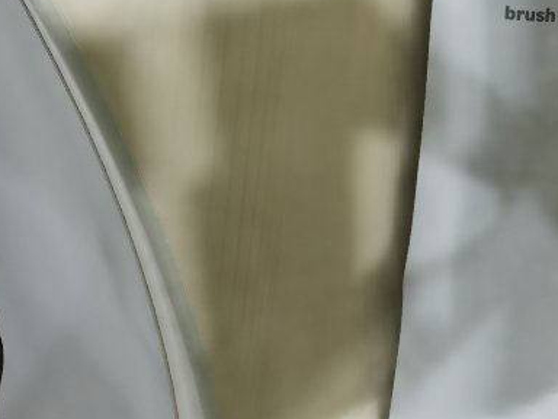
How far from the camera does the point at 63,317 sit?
0.770 feet

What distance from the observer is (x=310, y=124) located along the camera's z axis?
0.125 metres

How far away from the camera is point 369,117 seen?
12.8cm

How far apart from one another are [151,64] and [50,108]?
0.074 m

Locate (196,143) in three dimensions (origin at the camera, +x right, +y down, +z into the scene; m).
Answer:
(-0.010, -0.008, 0.119)

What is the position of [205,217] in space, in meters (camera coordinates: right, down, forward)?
(-0.009, 0.001, 0.125)

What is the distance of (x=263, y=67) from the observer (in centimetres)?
11.8

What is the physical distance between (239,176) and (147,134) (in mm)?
14

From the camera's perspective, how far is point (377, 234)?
0.138 m

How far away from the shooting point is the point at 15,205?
23.4 centimetres

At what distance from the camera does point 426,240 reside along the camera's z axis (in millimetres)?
134

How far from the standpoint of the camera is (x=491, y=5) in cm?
11.8

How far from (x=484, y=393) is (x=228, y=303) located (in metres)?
0.044

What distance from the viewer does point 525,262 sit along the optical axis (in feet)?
0.451

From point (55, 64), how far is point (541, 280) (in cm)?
7.3

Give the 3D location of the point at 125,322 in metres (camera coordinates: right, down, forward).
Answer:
(-0.031, 0.023, 0.197)
